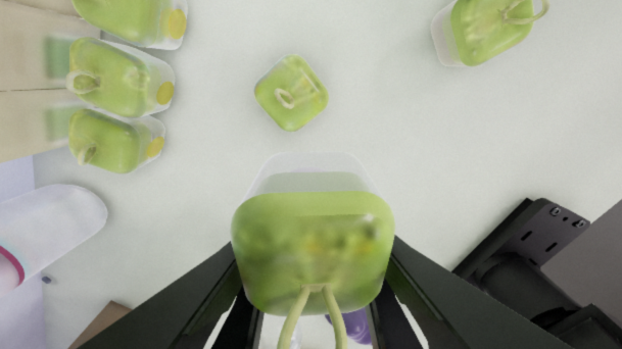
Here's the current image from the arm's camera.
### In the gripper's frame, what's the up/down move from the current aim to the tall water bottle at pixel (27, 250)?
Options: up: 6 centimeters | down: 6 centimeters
down: 6 centimeters

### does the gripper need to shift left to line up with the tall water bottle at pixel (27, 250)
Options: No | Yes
Yes

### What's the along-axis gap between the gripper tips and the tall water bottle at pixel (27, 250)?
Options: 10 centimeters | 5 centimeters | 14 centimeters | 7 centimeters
5 centimeters

